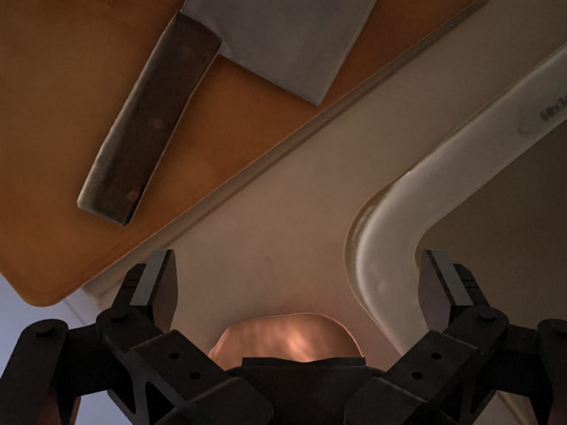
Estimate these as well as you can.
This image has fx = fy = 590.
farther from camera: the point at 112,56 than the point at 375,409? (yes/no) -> Yes
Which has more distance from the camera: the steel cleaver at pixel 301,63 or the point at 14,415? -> The steel cleaver at pixel 301,63
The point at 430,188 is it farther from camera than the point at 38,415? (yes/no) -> Yes
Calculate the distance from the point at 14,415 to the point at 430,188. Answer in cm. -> 28.6 cm
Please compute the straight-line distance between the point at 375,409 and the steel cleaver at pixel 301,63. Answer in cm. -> 28.1 cm
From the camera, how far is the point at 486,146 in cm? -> 36.2 cm
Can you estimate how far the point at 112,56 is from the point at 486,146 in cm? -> 23.4 cm
